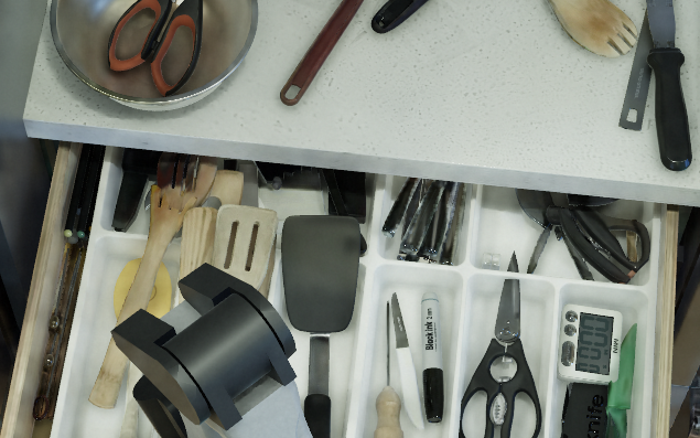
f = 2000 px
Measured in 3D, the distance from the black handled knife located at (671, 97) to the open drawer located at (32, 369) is 2ft.
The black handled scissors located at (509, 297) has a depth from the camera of 7ft.
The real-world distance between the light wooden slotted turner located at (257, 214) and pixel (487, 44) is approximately 1ft.
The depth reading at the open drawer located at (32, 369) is 6ft.
